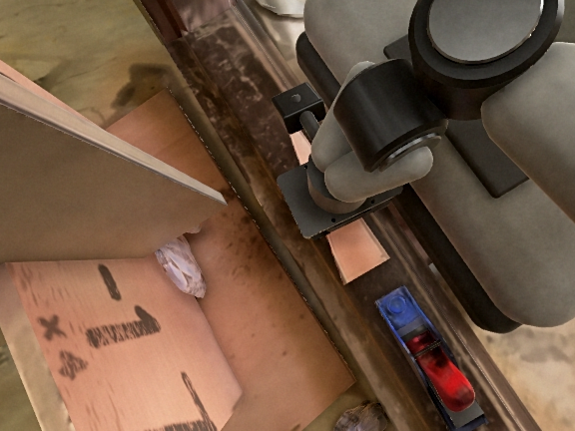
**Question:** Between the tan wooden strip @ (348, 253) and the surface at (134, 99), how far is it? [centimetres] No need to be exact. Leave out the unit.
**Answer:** 48

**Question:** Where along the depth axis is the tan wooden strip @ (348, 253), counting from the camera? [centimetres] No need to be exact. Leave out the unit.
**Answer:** 39

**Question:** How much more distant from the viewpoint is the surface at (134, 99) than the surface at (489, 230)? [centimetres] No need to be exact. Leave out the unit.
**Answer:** 28

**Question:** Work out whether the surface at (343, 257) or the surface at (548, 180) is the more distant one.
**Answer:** surface at (343, 257)

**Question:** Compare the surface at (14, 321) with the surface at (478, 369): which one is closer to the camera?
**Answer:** surface at (14, 321)

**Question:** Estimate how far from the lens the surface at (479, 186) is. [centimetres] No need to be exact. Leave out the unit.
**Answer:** 33

